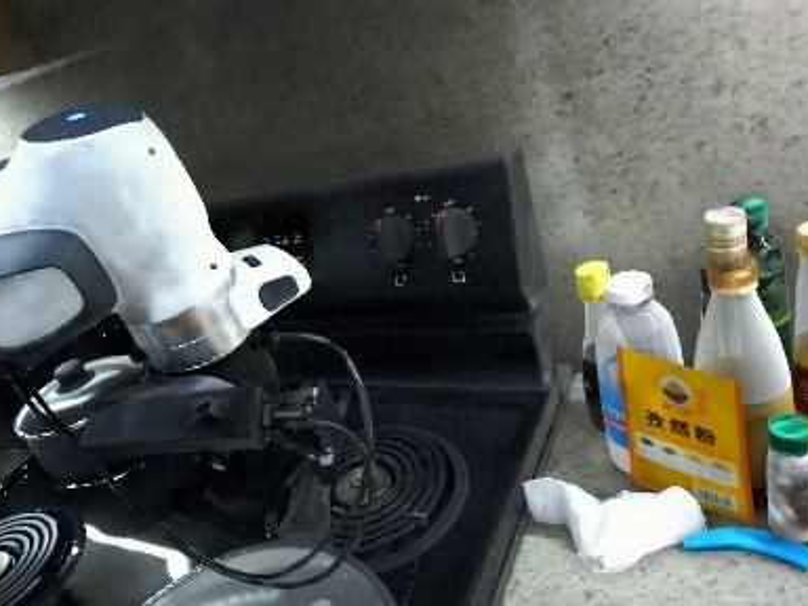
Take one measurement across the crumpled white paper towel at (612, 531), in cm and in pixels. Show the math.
True size ~ 6.9 cm
Edge pixels: (610, 571), (615, 494)
Size in pixels = sqrt((615 - 610)**2 + (571 - 494)**2) = 77 px
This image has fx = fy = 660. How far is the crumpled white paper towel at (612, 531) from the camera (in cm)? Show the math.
Depth = focal length * true size / size in pixels = 660 * 6.9 / 77 = 59.1 cm
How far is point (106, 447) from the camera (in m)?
0.437
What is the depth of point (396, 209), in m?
0.762
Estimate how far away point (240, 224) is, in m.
0.893
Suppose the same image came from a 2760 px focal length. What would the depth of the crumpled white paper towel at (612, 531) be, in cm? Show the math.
Depth = focal length * true size / size in pixels = 2760 * 6.9 / 77 = 247.3 cm
